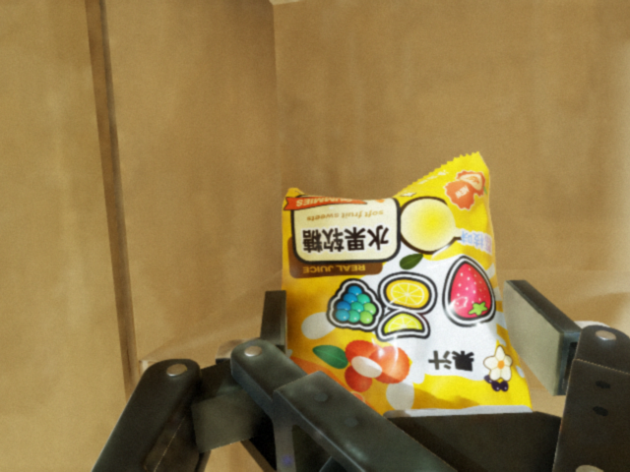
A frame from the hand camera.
How much distance separates the camera from the point at (403, 280)?
Answer:
About 15.6 cm.
The point at (184, 100) from the point at (403, 280), distance?
Answer:
Estimated: 23.6 cm.
How far does the point at (76, 263) lie from the point of view of this shot?
Answer:
20.7 cm from the camera.
What distance separates the point at (471, 159) from the point at (449, 280)?
Answer:
5.2 cm or so.
Let me know the depth of the point at (471, 159).
Answer:
Roughly 17.4 cm from the viewpoint.
